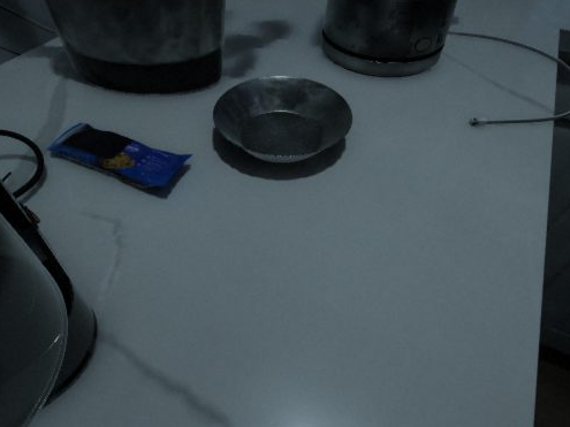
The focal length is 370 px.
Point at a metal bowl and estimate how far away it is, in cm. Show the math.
Location: (270, 130)
Edges: (213, 119), (352, 119)
Span in pixels = 352 - 213 = 139 px
Actual span ~ 13.3 cm
Depth = focal length * actual span / span in pixels = 370 * 13.3 / 139 = 35.4 cm
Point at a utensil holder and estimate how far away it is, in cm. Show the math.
Location: (115, 10)
Edges: (48, 10), (225, 10)
Span in pixels = 225 - 48 = 177 px
Actual span ~ 18.7 cm
Depth = focal length * actual span / span in pixels = 370 * 18.7 / 177 = 39.1 cm
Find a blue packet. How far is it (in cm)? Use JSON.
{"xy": [84, 137], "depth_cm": 35.8}
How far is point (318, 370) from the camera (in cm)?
22.5
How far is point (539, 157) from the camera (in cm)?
35.3
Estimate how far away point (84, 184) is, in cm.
33.4
